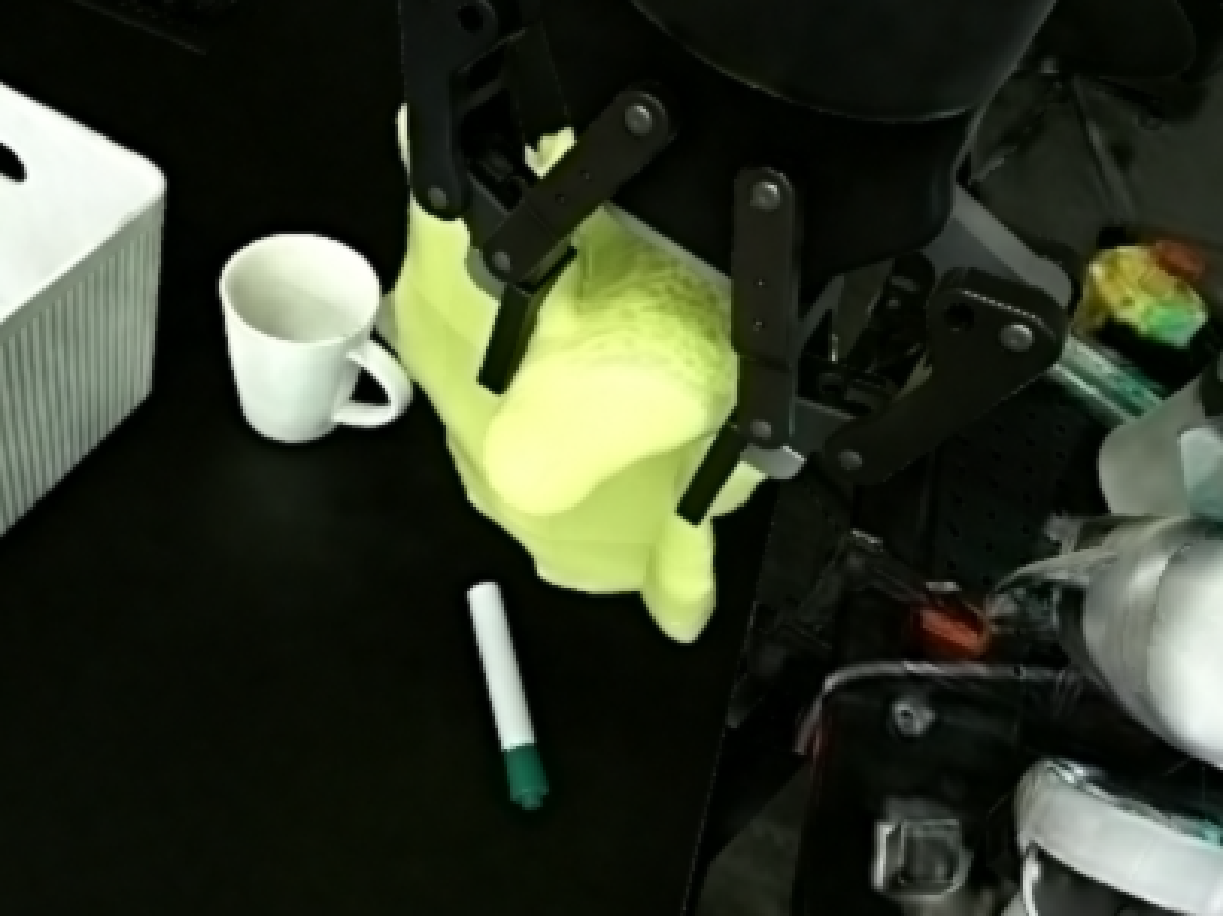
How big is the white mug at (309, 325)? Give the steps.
Actual size ≈ 11.9 cm
Edges: (289, 233), (333, 427)
Size in the image = sqrt((333 - 289)^2 + (427 - 233)^2) = 199 px
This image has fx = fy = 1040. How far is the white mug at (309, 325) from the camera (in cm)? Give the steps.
Depth = focal length * actual size / size in the image = 1040 * 11.9 / 199 = 62.2 cm
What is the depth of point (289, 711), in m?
0.527
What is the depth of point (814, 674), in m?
0.658
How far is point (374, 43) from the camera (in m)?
0.899
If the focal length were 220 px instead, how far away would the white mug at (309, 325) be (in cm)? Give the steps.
Depth = focal length * actual size / size in the image = 220 * 11.9 / 199 = 13.2 cm
